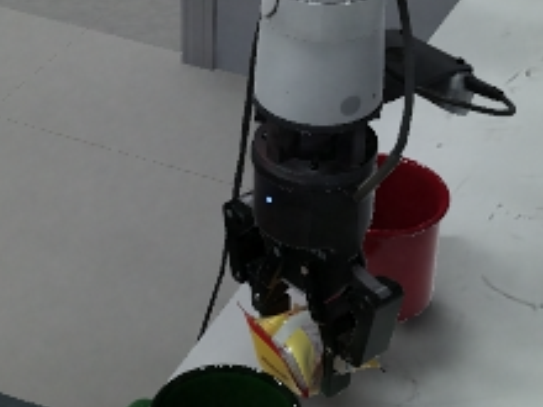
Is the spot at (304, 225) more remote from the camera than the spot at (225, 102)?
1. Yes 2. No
2
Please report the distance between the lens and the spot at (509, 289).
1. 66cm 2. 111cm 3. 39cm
2
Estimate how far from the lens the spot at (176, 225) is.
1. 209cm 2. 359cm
1
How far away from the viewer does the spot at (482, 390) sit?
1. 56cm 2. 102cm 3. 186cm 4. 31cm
2
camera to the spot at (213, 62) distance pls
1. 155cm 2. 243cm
2
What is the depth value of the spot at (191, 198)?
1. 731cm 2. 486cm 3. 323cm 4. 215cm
4
